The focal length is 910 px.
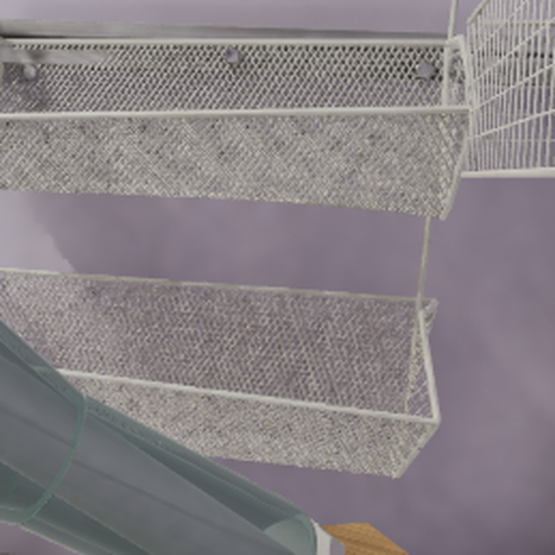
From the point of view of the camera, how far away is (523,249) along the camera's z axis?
68.1cm

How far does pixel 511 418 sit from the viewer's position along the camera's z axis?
697 millimetres

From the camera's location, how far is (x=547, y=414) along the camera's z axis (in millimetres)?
695

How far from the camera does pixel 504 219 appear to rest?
680mm

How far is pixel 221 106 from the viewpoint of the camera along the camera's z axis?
0.65 m

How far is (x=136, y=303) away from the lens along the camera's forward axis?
675 mm

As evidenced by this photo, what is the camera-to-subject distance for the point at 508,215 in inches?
26.73

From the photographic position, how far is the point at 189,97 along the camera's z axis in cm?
65.7

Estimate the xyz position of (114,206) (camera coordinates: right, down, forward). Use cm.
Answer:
(-12.4, -5.3, 69.7)

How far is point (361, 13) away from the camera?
66.7 cm

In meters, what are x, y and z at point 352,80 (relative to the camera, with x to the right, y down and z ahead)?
(0.047, -0.131, 0.673)

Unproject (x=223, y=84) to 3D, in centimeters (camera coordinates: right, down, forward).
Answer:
(-3.9, -12.9, 65.4)
